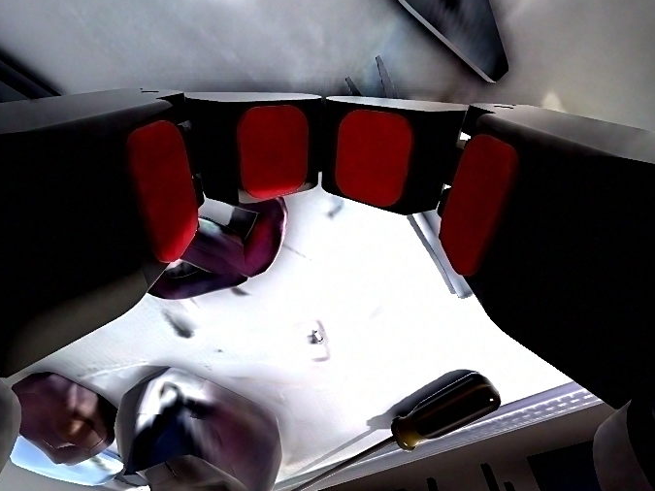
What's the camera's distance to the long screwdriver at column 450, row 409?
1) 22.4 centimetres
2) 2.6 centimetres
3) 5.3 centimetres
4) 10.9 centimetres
1) 22.4 centimetres
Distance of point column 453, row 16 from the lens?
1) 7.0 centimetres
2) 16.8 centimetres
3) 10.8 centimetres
3) 10.8 centimetres
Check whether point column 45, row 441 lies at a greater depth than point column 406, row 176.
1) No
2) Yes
2) Yes
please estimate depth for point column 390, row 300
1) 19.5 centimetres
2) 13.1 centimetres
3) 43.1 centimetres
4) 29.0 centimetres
1) 19.5 centimetres
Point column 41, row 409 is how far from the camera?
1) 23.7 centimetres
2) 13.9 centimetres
1) 23.7 centimetres
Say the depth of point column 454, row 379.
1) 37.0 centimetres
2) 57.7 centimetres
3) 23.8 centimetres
3) 23.8 centimetres
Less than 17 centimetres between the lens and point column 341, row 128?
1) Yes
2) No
1) Yes
